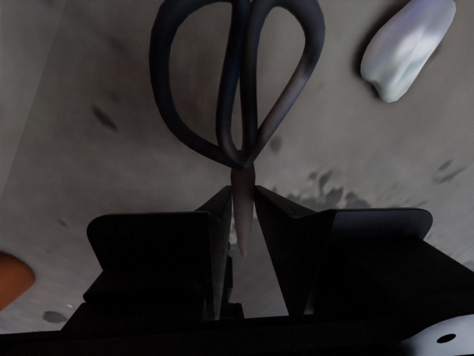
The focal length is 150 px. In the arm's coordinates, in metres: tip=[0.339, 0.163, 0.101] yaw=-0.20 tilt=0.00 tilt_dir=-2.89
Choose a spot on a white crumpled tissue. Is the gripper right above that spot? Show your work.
White crumpled tissue: at (402, 32)
Where the gripper would land: (236, 167)
Error right in the image ≈ 0.127 m
Error up in the image ≈ 0.114 m
Image right, in the arm's axes = (cos(yaw), sin(yaw)) = (cos(-0.20), sin(-0.20)) = (0.980, -0.199)
Image up, in the arm's axes = (-sin(yaw), cos(yaw)) = (0.199, 0.980)
Move = error right × image right + error up × image up = 0.127 × (0.980, -0.199) + 0.114 × (0.199, 0.980) = (0.147, 0.086) m
New position = tip + move = (0.339, 0.163) + (0.147, 0.086) = (0.486, 0.249) m
Distance to move = √(0.147² + 0.086²) = 0.170 m
Lined up (within 0.02 m)? 0.170 ≥ 0.02, so no
